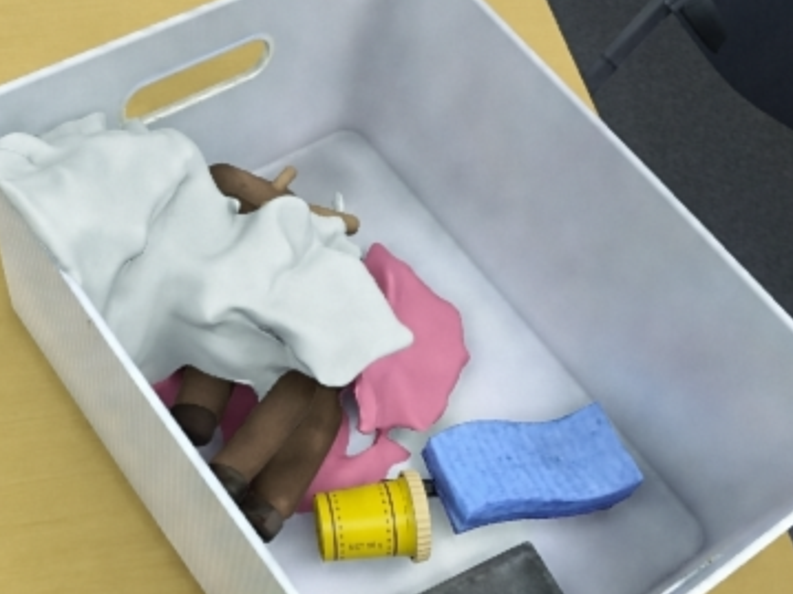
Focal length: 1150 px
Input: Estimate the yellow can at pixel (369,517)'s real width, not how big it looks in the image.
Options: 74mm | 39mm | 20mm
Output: 39mm
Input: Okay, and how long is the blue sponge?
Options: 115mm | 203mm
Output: 115mm
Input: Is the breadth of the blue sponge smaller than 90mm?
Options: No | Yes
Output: Yes
